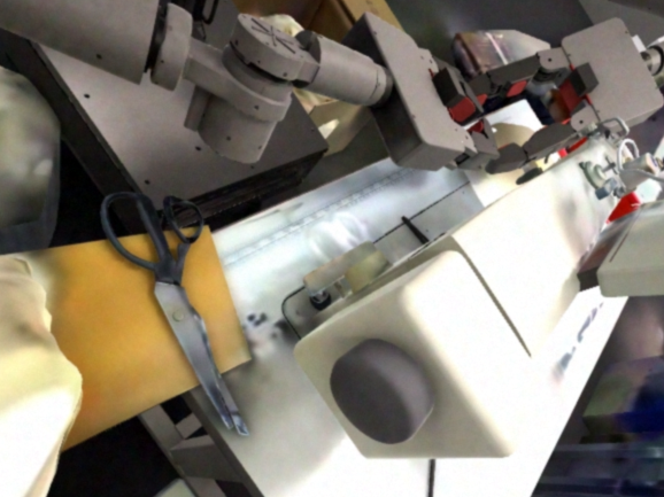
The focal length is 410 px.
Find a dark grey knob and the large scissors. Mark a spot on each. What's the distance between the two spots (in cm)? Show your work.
Dark grey knob: pixel (363, 391), depth ≈ 27.4 cm
Large scissors: pixel (182, 327), depth ≈ 40.0 cm
Offset in the image plane ≈ 17.3 cm
Depth offset = 40.0 − 27.4 = 12.6 cm
Distance = √(offset in the image plane² + depth offset²) = √(17.3² + 12.6²) = 21.4 cm
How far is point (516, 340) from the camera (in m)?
0.308
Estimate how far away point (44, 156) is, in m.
0.831
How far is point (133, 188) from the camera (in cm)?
80.5
